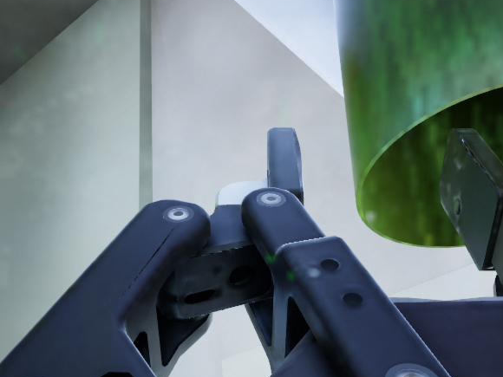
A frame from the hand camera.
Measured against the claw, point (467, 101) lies right.
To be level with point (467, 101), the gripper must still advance 4.8 centimeters.
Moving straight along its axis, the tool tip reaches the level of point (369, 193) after 0.6 centimeters.
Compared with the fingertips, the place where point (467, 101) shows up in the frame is higher.
